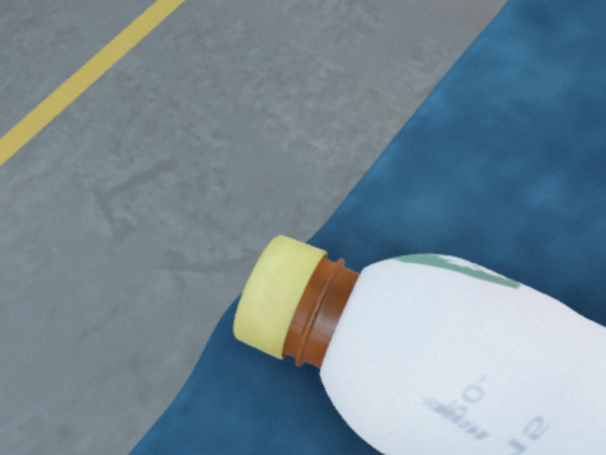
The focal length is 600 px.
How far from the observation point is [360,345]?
0.17 metres

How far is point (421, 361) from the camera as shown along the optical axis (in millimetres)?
162

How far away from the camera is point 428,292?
171mm

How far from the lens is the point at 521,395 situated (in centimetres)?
15.7

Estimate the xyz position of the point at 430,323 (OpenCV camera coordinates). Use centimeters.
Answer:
(3.5, 2.7, 16.5)

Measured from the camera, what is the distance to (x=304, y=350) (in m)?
0.19

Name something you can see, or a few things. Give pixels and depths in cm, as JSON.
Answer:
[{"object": "white bottle", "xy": [416, 389], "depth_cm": 16.1}]

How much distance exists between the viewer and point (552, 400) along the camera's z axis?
0.514 feet

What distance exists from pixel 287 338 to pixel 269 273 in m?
0.02

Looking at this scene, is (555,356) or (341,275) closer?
(555,356)

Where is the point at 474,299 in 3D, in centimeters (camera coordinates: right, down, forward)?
(4.8, 2.0, 16.9)

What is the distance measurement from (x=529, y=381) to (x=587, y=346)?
0.02 meters

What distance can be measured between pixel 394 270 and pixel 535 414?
0.06 metres

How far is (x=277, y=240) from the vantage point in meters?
0.20

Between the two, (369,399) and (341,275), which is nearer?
(369,399)

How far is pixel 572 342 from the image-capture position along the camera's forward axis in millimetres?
165

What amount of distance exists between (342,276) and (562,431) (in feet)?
0.25
